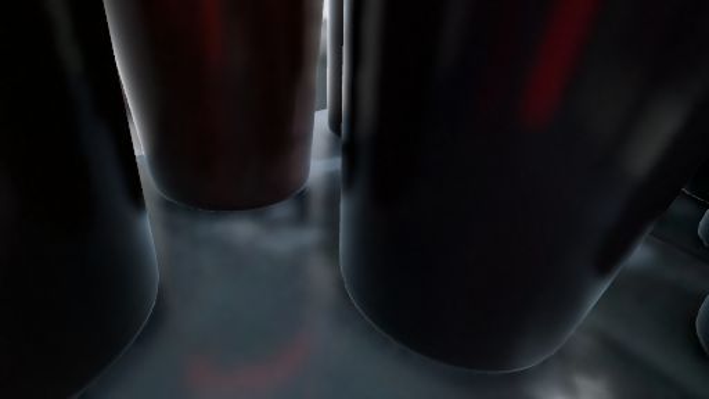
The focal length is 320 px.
The picture puts the spot at pixel (669,165) at a depth of 2.0 in.
Of the two, the spot at pixel (115,119) and the spot at pixel (230,143), the farther is the spot at pixel (230,143).
The estimated depth of the spot at pixel (400,234) from the camera is 2.7 in.
